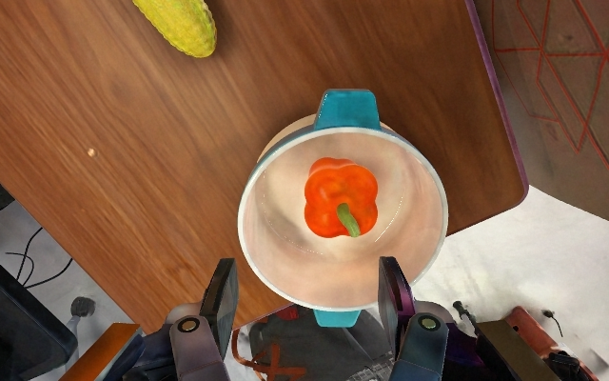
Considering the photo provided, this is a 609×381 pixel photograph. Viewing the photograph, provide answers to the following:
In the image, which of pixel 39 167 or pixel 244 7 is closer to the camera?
pixel 244 7

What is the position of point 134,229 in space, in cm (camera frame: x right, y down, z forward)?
(-13.2, 3.0, 28.7)

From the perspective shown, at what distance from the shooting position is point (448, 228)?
0.290m

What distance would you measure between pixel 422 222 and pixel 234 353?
115.6 cm

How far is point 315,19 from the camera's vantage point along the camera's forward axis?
0.227 m

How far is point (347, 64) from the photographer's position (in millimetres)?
238

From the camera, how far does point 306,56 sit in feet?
0.775

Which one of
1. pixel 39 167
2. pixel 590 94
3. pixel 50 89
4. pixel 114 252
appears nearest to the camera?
pixel 590 94

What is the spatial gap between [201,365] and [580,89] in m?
0.250

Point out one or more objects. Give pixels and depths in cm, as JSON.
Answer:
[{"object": "orange-red bell pepper", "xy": [350, 208], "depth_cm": 21.7}]

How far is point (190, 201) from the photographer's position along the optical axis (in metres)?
0.278

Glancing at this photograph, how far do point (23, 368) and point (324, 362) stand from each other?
0.926 metres

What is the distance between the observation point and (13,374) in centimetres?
35.7

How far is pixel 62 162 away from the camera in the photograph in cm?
26.4

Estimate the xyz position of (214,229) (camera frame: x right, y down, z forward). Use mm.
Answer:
(-70, 30, 288)

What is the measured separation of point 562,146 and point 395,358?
22.1cm

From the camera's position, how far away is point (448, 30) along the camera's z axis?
23.1cm

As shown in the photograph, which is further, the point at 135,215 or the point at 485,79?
the point at 135,215
